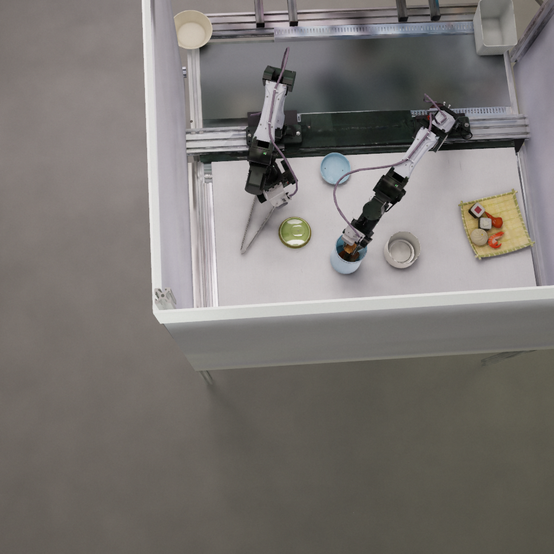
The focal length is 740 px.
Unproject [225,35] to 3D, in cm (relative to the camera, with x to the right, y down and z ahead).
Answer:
(-19.1, -89.5, 273.8)

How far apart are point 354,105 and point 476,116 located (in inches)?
17.72

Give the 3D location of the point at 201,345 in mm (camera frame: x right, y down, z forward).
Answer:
(-196, 177, 1916)

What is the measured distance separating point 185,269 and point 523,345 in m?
1.125

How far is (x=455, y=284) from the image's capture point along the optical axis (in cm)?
254.9

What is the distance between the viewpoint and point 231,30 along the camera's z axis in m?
2.744

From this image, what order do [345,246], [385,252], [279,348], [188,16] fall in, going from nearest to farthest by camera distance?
1. [279,348]
2. [345,246]
3. [385,252]
4. [188,16]

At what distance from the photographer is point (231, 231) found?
256.0cm

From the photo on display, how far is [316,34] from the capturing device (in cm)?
273.3

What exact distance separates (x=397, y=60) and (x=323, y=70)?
0.280 metres

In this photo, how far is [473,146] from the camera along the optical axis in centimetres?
268.9

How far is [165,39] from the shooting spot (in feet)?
6.463

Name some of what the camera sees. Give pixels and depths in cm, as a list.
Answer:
- yellow woven square mat [518,229]: 259.2 cm
- beige round container [198,34]: 272.2 cm
- off-white bin [489,41]: 276.1 cm
- green round lid [297,229]: 256.0 cm

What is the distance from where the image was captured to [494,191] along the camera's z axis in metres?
2.633

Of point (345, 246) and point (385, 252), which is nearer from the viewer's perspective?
point (345, 246)

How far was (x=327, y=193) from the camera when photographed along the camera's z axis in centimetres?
260.6

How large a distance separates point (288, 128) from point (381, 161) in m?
0.355

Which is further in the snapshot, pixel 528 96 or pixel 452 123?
pixel 528 96
